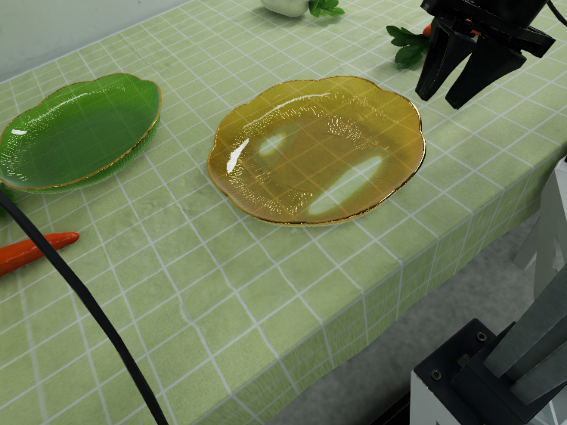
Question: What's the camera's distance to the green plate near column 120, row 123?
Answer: 570 millimetres

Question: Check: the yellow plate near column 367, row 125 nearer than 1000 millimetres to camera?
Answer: Yes

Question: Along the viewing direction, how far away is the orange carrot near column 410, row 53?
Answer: 550 millimetres

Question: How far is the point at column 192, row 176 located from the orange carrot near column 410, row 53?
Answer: 368 millimetres

